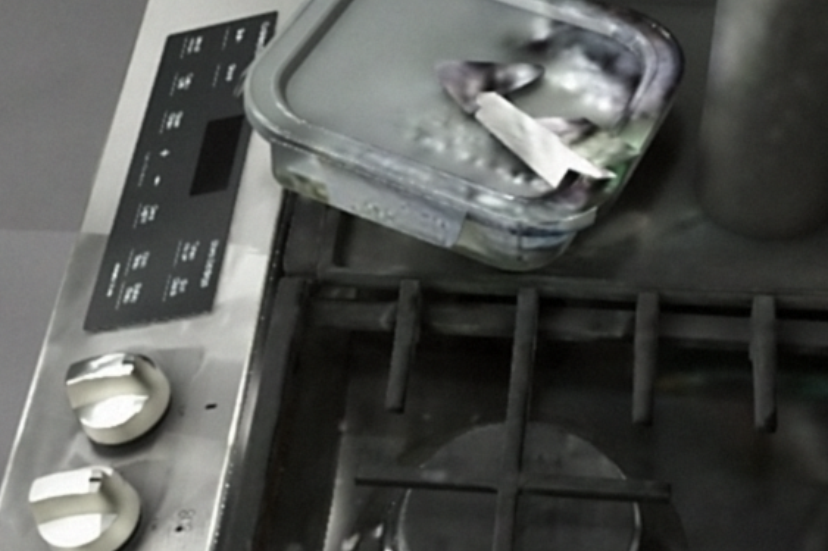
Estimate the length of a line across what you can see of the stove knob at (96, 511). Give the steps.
Actual size ≈ 5.1 cm
Edges: (39, 531), (137, 498)
Apparent size = √((137 - 39)² + (531 - 498)²) = 103 px
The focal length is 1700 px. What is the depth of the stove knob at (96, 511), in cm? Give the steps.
Distance = focal length · actual size / apparent size = 1700 · 5.1 / 103 = 84.2 cm
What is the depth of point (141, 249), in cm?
96.2
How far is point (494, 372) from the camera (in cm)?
91.9
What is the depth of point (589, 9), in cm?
90.3
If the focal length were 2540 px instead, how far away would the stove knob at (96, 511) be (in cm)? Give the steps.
Distance = focal length · actual size / apparent size = 2540 · 5.1 / 103 = 125.8 cm
